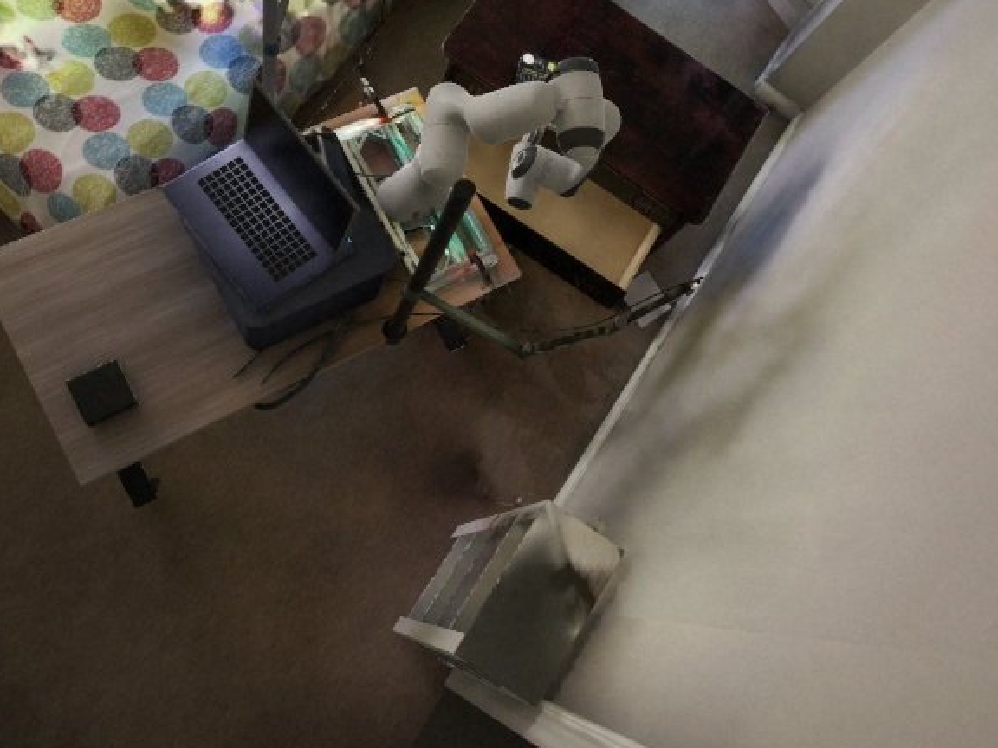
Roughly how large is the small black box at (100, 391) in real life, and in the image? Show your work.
True span ≈ 12.7 cm
Edges: (90, 368), (113, 418)
Span in the image = √((113 - 90)² + (418 - 368)²) = 55 px
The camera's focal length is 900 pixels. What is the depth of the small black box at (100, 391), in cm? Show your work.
Depth = focal length · true span / span in the image = 900 · 12.7 / 55 = 207.8 cm
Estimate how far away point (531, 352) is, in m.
1.950
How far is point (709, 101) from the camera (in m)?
2.736
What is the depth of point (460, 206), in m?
1.508
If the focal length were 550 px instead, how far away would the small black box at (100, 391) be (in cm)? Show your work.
Depth = focal length · true span / span in the image = 550 · 12.7 / 55 = 127.0 cm
